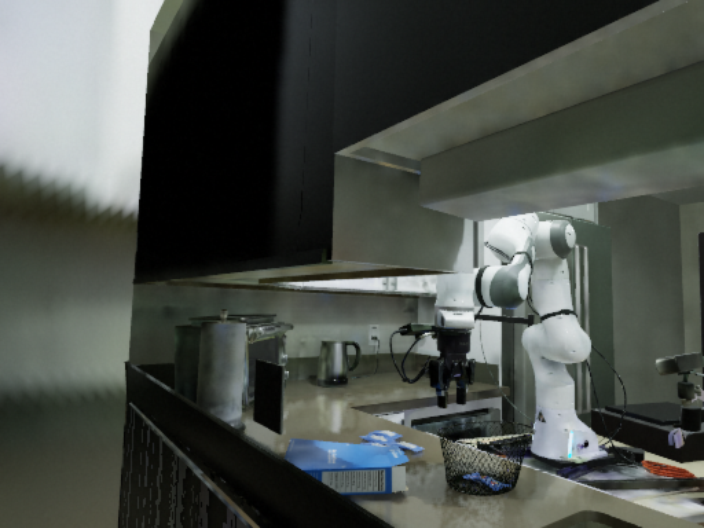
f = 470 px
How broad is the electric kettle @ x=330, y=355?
roughly 0.19 m
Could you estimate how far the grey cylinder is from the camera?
1.32 m or so.
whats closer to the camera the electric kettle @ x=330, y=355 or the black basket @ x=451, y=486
Going with the black basket.
